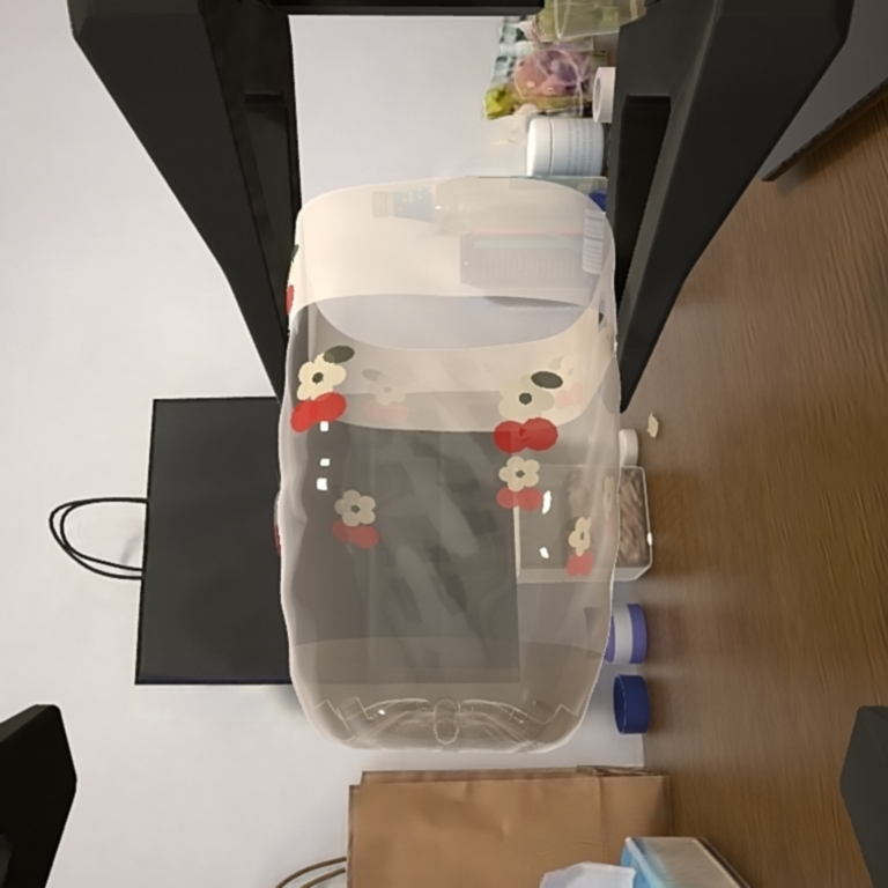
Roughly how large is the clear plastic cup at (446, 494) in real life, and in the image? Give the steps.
Physical span ~ 9.7 cm
Edge pixels: (442, 751), (453, 176)
Span in the image = sqrt((453 - 442)**2 + (751 - 176)**2) = 575 px
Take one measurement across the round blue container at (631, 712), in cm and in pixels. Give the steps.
Physical span ~ 5.1 cm
Edge pixels: (631, 675), (631, 734)
Span in the image = 734 - 675 = 59 px
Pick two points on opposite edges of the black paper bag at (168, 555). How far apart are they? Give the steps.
Physical span ~ 24.8 cm
Edge pixels: (162, 398), (173, 685)
Span in the image = sqrt((173 - 162)**2 + (685 - 398)**2) = 287 px
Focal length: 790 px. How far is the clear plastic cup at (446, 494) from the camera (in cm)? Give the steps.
Distance = focal length * physical span / span in the image = 790 * 9.7 / 575 = 13.3 cm
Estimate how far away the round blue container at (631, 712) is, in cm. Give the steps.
Distance = focal length * physical span / span in the image = 790 * 5.1 / 59 = 68.3 cm
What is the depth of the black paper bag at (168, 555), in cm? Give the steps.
Distance = focal length * physical span / span in the image = 790 * 24.8 / 287 = 68.3 cm
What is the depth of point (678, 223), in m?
0.13
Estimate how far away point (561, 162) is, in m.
0.91
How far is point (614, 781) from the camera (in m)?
0.66
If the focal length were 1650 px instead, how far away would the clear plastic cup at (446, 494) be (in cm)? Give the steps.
Distance = focal length * physical span / span in the image = 1650 * 9.7 / 575 = 27.8 cm
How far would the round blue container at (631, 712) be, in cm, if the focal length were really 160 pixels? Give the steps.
Distance = focal length * physical span / span in the image = 160 * 5.1 / 59 = 13.8 cm
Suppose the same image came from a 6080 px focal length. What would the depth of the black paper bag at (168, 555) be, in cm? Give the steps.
Distance = focal length * physical span / span in the image = 6080 * 24.8 / 287 = 525.4 cm
